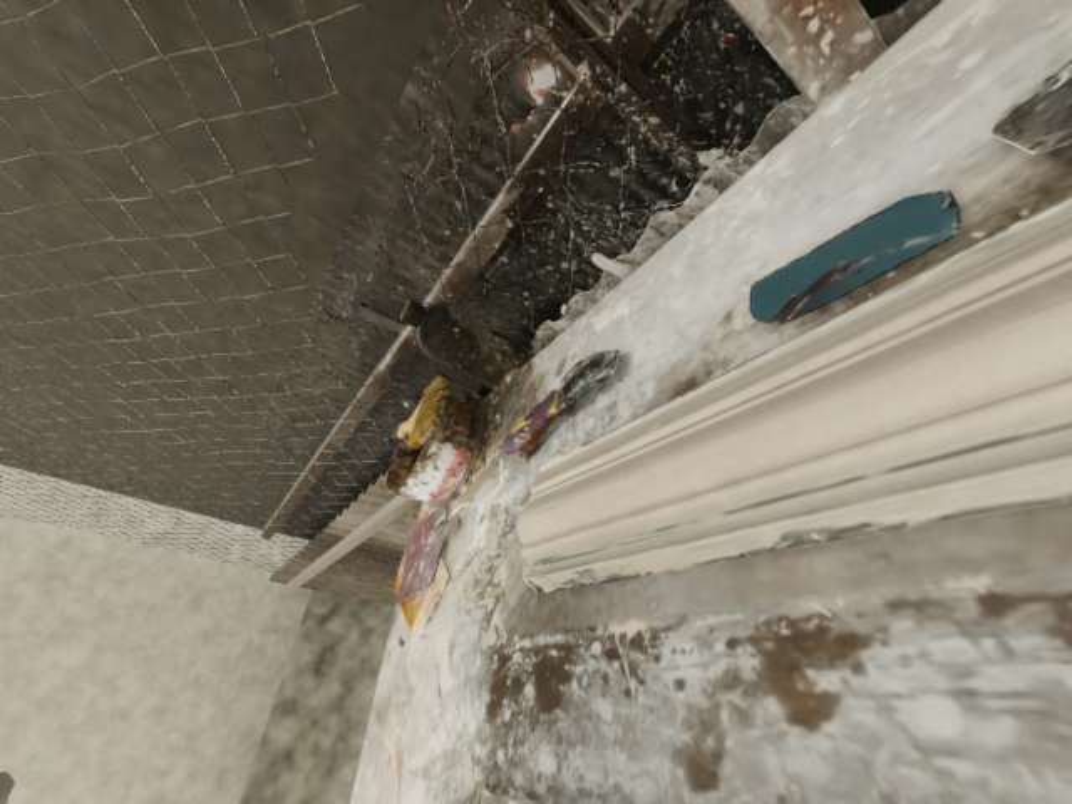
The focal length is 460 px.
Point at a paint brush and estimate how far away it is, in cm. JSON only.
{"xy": [438, 391], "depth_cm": 57.0}
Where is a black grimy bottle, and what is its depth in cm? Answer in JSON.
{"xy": [474, 337], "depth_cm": 59.5}
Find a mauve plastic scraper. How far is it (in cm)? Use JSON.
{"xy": [432, 541], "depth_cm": 59.3}
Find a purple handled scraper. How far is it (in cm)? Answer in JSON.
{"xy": [536, 419], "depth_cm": 45.8}
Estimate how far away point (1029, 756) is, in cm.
14.3
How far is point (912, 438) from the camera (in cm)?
18.5
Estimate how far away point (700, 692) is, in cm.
23.5
